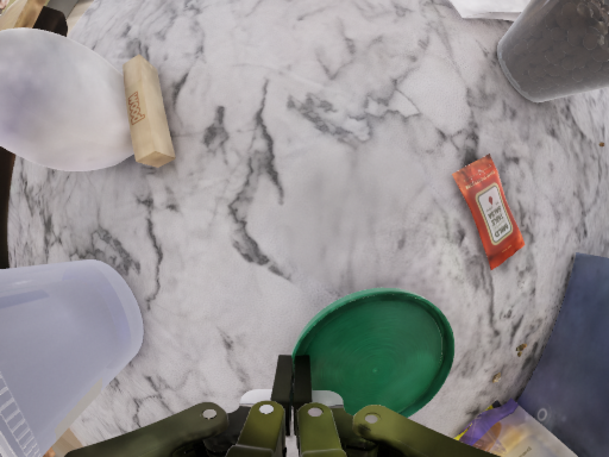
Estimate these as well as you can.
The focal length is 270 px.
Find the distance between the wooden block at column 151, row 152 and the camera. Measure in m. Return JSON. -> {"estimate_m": 0.128}
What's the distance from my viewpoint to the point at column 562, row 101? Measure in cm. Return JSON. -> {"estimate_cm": 13.9}
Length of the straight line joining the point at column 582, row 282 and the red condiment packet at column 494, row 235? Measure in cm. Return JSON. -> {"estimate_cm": 11.0}
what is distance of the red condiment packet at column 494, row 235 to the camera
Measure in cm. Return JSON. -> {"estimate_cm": 14.1}
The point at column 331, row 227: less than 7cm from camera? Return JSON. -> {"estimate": false}
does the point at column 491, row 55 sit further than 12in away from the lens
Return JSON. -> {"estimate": false}
